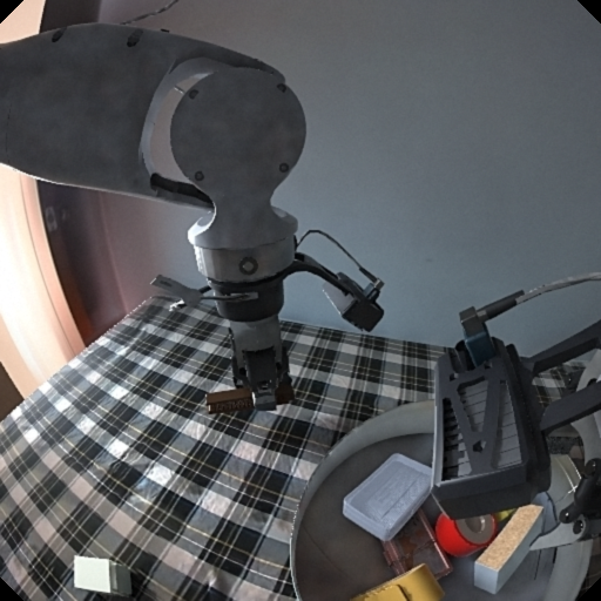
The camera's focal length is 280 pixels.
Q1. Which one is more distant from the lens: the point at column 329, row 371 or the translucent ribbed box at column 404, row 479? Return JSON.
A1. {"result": "point at column 329, row 371"}

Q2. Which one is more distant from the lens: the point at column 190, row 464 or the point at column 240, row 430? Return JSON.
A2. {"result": "point at column 240, row 430"}

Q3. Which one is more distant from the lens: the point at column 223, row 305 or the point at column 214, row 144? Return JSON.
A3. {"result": "point at column 223, row 305"}

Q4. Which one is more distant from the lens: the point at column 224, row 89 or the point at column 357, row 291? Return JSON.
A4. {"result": "point at column 357, row 291"}

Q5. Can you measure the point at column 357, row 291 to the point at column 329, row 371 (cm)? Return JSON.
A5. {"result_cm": 16.2}

